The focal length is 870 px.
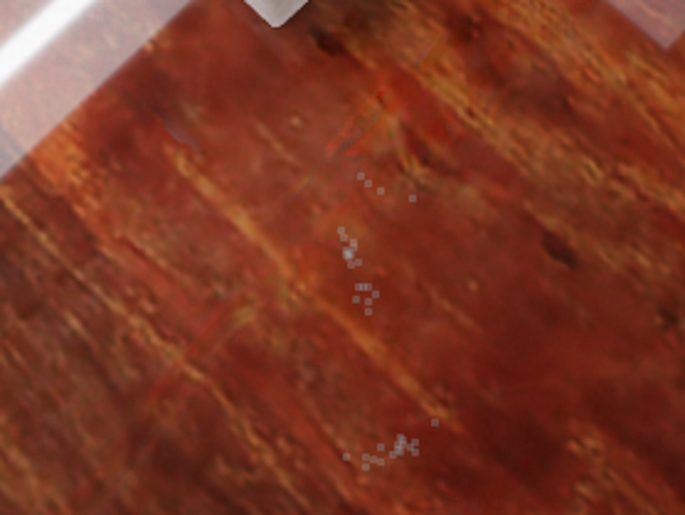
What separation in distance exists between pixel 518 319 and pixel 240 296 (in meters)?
0.127

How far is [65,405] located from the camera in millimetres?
405

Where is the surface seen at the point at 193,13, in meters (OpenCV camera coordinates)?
(-0.073, -0.121, 0.426)

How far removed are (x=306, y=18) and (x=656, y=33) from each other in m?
0.172

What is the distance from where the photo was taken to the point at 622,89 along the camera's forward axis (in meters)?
0.404

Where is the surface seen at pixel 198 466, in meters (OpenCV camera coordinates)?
(-0.062, 0.090, 0.397)

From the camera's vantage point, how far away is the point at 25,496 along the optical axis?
15.73 inches

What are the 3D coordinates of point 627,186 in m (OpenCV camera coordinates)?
(0.134, -0.034, 0.398)

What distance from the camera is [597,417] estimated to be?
386 millimetres

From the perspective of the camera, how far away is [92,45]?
0.428 meters

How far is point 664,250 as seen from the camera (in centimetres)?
39.3

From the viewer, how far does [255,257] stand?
0.407 m

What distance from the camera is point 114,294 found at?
16.14 inches

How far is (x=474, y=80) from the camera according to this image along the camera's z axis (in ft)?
1.347
